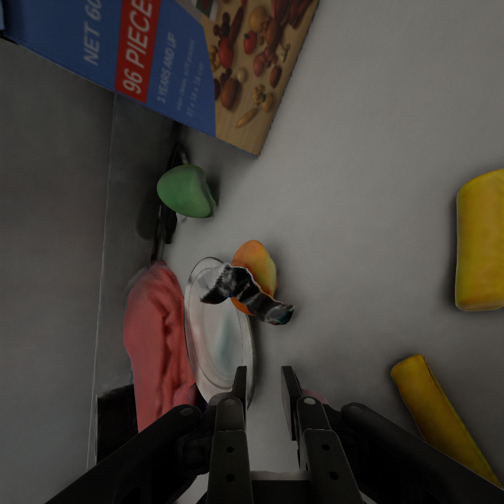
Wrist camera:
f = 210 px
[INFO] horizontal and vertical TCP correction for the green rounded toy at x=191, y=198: Left by 7.6 cm; up by 15.4 cm
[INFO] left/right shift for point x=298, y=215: Right by 2.7 cm
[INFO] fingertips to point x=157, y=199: 35.9 cm
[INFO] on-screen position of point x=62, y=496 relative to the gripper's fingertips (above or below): Below
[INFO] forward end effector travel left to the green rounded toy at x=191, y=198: 7.8 cm
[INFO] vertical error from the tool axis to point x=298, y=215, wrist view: Up by 11.6 cm
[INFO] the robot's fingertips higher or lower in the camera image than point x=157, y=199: Lower
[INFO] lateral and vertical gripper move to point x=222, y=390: Left by 3.9 cm; down by 4.7 cm
